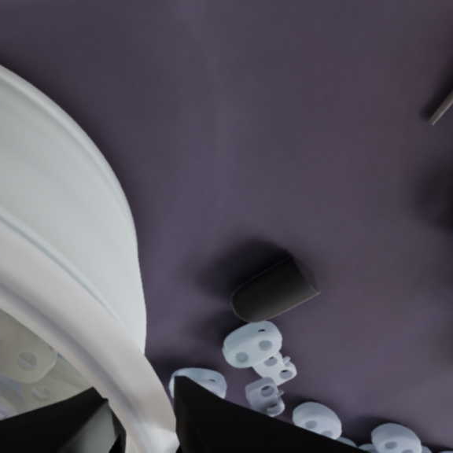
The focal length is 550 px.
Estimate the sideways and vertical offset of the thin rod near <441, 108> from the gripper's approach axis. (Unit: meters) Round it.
Right 0.08m, then up 0.07m
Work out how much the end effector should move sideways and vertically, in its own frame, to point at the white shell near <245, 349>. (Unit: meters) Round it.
Right 0.03m, then down 0.02m
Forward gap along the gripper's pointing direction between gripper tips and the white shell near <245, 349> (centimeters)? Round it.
Around 7cm
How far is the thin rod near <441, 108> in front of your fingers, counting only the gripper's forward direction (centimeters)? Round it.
Around 4cm
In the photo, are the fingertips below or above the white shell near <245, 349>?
Below
